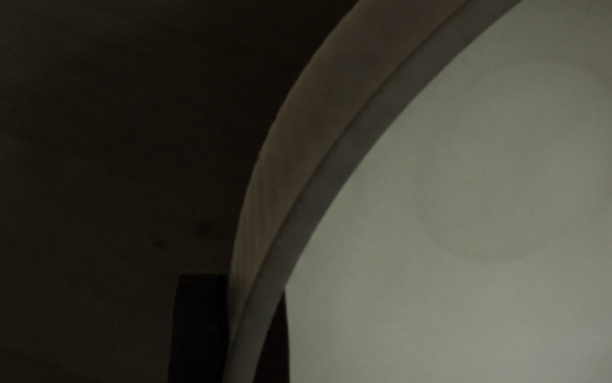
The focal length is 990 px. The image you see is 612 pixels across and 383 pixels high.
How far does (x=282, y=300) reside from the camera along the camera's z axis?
0.14 meters

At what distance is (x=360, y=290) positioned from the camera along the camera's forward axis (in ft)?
0.64

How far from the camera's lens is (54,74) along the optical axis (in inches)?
7.80

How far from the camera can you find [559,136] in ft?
0.65

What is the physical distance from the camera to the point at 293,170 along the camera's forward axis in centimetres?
12.1

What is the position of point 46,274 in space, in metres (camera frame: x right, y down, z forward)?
(-0.058, 0.019, 0.219)

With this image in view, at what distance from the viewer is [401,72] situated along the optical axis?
4.11 inches

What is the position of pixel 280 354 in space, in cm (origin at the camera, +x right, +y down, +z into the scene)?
(-0.3, 2.1, 12.7)

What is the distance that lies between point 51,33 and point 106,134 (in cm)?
2.5

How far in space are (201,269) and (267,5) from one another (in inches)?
2.51

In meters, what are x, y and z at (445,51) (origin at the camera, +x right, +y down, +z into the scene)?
(0.014, -0.014, 0.104)

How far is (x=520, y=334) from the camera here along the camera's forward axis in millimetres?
214

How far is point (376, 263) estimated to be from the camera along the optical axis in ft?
0.64

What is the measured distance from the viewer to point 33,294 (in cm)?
22.0
